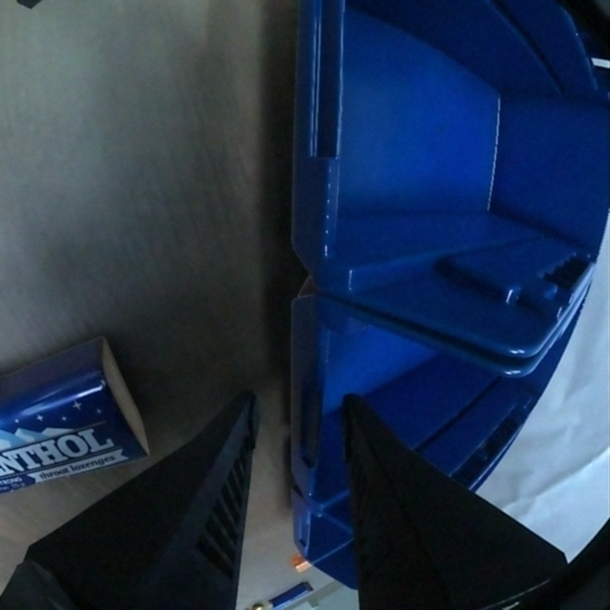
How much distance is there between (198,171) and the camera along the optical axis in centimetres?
7.7

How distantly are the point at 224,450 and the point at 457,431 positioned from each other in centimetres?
13.1

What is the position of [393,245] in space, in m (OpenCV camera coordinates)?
(0.023, -0.016, 0.077)

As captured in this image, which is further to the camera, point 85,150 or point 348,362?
point 348,362

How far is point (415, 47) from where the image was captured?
0.292 feet

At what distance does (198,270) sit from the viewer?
0.090m

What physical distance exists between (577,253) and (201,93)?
17.3cm

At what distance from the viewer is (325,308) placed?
6.8 cm

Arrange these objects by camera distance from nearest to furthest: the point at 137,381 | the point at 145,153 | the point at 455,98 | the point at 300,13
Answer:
the point at 300,13
the point at 145,153
the point at 137,381
the point at 455,98

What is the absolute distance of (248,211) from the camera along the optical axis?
0.091 metres

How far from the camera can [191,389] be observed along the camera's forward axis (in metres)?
0.106

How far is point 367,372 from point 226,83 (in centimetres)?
14.5

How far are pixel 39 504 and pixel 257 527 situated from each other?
15.5cm

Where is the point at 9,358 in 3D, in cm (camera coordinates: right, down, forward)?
(-9.3, 1.7, 6.2)

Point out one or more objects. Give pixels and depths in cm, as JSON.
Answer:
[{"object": "blue pack", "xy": [75, 411], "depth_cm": 6.0}]

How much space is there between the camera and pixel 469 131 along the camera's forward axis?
12.8 cm

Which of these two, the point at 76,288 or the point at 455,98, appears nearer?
the point at 76,288

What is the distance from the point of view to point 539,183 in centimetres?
13.1
